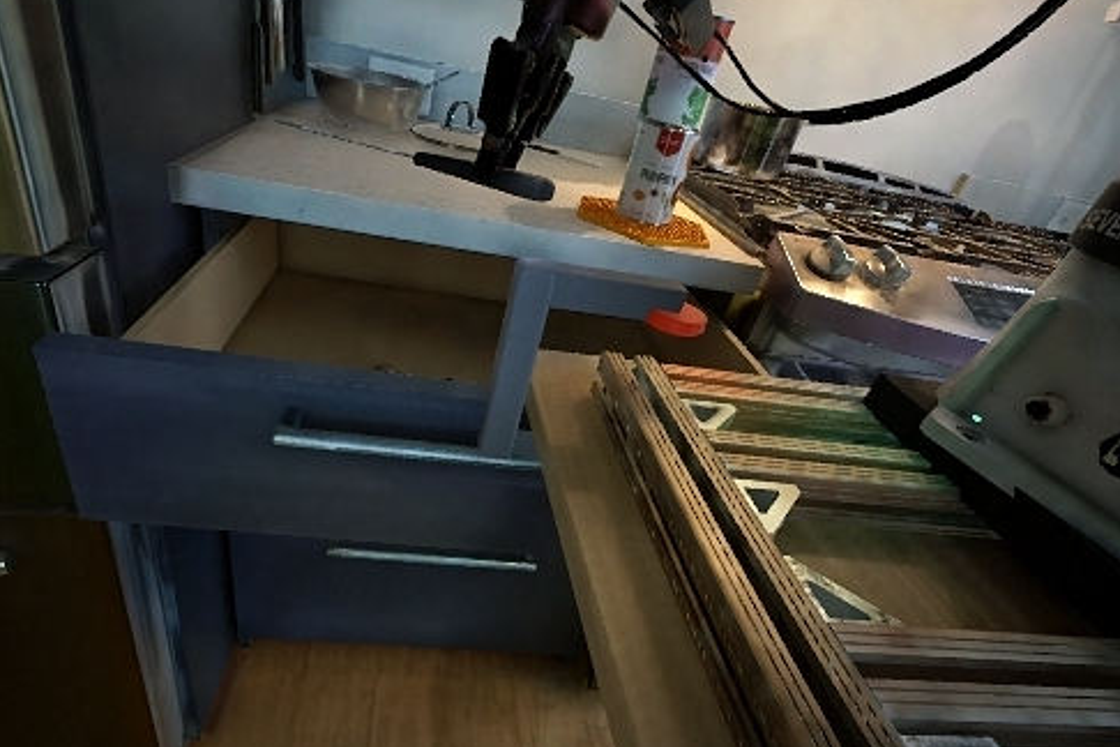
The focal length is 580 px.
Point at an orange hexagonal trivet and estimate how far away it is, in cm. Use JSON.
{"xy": [611, 220], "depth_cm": 71.6}
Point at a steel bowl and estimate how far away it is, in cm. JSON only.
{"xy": [358, 102], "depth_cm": 88.4}
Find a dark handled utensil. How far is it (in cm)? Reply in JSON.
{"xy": [524, 185], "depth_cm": 47.5}
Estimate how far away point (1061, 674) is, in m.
0.226
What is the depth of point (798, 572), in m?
0.241
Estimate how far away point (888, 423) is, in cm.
36.5
